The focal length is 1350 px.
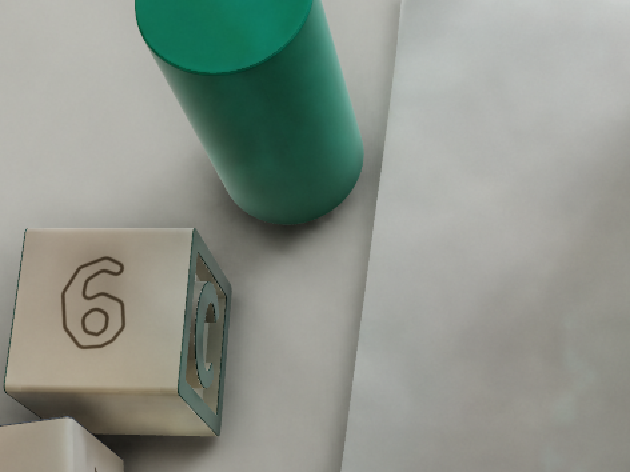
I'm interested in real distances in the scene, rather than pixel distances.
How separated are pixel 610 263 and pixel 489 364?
0.029 m

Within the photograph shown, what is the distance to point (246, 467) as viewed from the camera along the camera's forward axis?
24.4 centimetres

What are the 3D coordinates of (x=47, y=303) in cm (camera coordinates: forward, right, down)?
(22.9, -4.5, 1.1)

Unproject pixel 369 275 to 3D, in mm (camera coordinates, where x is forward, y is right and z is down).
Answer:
(251, 10, 7)

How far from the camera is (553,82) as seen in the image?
0.260 metres

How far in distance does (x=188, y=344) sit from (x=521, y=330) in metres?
0.060

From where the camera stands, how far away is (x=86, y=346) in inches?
8.84

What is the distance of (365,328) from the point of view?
246 millimetres

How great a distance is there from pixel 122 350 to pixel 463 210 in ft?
0.233

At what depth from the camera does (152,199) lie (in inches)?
10.53

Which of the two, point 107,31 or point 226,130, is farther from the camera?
point 107,31

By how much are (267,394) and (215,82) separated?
67mm

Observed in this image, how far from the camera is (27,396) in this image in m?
0.226

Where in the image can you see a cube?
(139,319)

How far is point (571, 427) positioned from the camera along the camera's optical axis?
23.4cm

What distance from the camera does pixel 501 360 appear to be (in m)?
0.240
